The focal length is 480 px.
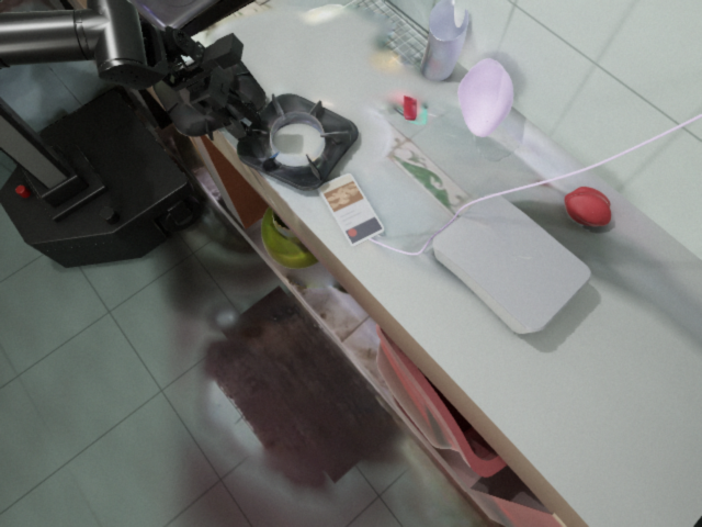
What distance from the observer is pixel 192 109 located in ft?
3.61

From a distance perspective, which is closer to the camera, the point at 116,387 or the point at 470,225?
the point at 470,225

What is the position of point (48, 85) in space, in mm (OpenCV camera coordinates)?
(-1341, -791, 2122)

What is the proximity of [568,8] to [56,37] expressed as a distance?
2.898 feet

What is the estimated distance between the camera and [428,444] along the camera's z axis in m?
1.65

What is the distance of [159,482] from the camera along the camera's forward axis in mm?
1703

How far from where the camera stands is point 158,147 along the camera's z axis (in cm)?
187.2

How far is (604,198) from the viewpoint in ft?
3.32

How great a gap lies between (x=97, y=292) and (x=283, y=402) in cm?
89.7

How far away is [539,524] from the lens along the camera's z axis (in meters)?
1.07

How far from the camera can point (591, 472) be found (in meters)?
0.86

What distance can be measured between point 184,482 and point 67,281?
37.47 inches

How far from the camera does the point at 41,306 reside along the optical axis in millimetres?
1937

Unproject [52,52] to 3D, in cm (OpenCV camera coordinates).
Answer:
(-46.9, -33.2, 75.1)

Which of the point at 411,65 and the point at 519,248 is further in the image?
the point at 411,65

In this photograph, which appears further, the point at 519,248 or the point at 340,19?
the point at 340,19

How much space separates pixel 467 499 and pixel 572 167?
1200 mm
